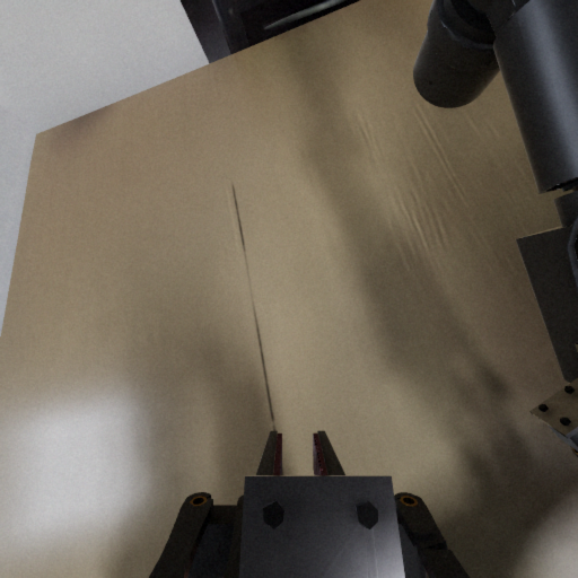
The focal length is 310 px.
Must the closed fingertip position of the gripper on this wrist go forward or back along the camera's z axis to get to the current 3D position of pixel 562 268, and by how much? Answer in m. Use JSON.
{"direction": "back", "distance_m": 0.026}

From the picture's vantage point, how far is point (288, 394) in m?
0.334

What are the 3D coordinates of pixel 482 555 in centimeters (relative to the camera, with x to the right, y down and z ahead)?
(15.9, 21.9, 25.2)

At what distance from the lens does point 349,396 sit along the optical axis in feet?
1.043

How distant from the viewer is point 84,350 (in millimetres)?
420

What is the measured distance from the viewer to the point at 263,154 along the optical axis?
464 millimetres

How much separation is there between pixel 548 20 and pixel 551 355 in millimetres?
269

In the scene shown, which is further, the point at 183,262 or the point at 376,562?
the point at 183,262

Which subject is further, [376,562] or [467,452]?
[467,452]

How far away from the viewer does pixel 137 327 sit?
412 mm

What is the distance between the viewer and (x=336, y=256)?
1.232ft

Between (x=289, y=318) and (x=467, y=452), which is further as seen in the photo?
(x=289, y=318)

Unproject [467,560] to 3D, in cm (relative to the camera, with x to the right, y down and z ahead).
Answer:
(14.7, 22.4, 25.3)

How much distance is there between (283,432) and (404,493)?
22.2 centimetres

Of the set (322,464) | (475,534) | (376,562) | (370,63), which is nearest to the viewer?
(376,562)

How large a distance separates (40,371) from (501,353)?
569 millimetres

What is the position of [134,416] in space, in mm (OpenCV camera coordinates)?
(-185, 153, 369)

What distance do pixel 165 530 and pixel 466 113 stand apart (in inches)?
23.78

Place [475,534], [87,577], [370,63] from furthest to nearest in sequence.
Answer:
[370,63] > [87,577] > [475,534]

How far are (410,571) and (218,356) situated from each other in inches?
11.52

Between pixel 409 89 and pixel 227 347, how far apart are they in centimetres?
43.6

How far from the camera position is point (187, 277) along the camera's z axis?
0.420 m

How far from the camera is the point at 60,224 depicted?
0.523m

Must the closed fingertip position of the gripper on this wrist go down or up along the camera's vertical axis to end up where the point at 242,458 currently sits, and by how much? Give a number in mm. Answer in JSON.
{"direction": "down", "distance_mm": 79}

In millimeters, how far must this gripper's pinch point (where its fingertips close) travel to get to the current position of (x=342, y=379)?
147

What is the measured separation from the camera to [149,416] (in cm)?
36.4

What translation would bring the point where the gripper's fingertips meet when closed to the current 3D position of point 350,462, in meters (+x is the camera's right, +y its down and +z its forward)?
(0.054, 0.068, 0.110)
